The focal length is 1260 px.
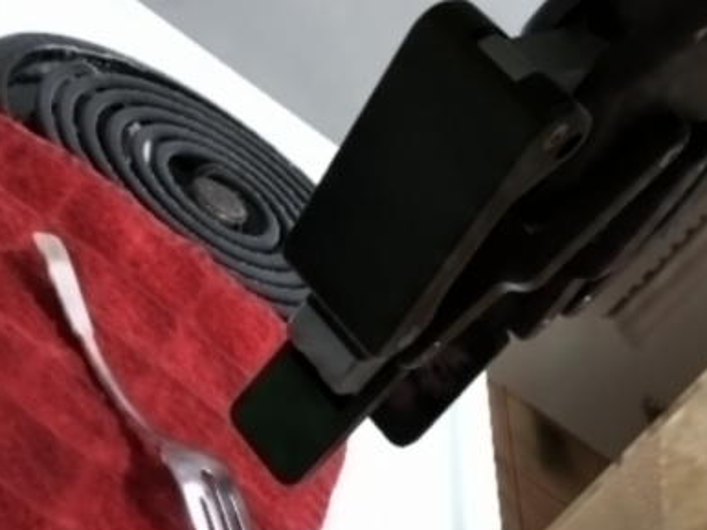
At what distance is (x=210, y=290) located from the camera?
510mm

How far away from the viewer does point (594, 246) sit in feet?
0.88

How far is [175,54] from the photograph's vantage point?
0.73 metres

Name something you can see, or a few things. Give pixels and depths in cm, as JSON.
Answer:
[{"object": "fork", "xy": [68, 294], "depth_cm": 43.6}]

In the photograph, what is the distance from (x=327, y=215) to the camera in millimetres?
214

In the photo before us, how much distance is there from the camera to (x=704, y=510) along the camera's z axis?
6.866 feet

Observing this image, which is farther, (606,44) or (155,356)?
(155,356)

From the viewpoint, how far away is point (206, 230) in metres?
0.56

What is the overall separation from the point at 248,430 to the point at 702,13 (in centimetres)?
12.1

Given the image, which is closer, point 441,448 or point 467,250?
point 467,250

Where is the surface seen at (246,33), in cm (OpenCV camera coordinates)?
(-8.2, -17.9, 97.4)

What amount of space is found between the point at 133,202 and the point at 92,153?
44 millimetres

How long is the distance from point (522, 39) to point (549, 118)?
0.02 metres

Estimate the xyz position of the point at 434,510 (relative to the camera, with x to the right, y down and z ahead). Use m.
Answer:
(0.033, 0.101, 0.517)

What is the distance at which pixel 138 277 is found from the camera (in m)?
0.49

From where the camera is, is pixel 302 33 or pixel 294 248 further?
pixel 302 33

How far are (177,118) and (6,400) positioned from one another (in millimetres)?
274

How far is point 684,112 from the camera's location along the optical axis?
0.24 meters
